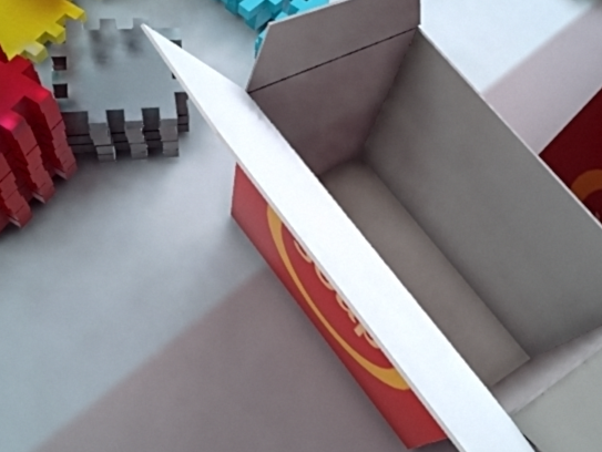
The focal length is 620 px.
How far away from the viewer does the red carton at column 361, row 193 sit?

0.282 metres

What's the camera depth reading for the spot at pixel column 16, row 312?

0.241 metres

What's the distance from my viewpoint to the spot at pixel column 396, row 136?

0.258 metres

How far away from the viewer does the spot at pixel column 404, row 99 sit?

0.240 metres

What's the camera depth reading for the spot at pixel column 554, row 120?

0.318 metres

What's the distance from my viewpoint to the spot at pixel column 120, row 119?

0.255 metres

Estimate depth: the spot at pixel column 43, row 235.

0.255 metres

